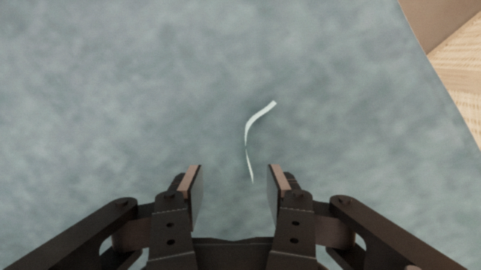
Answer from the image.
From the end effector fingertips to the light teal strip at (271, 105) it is 0.073 m.
